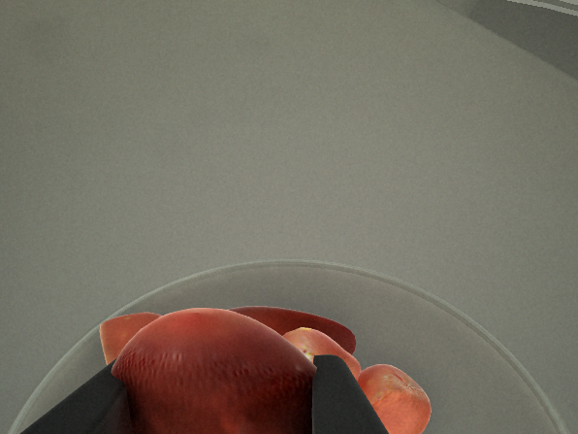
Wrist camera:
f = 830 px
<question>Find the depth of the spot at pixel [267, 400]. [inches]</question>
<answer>Seen from the camera, the spot at pixel [267, 400] lies at a depth of 3.2 inches.</answer>
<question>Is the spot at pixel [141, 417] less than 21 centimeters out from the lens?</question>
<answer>Yes</answer>
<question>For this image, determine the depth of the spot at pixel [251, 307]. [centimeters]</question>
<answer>The range from the camera to the spot at pixel [251, 307] is 17.8 centimeters.</answer>
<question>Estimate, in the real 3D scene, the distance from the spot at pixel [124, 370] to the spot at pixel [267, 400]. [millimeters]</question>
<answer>Measured in 3D, the distance from the spot at pixel [124, 370] to the spot at pixel [267, 400] is 15 millimeters.</answer>
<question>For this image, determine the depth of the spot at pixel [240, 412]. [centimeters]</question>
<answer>Relative to the camera, the spot at pixel [240, 412] sits at a depth of 7.9 centimeters.</answer>
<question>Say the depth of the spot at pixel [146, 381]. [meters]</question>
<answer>The estimated depth of the spot at pixel [146, 381] from the camera is 0.080 meters.</answer>
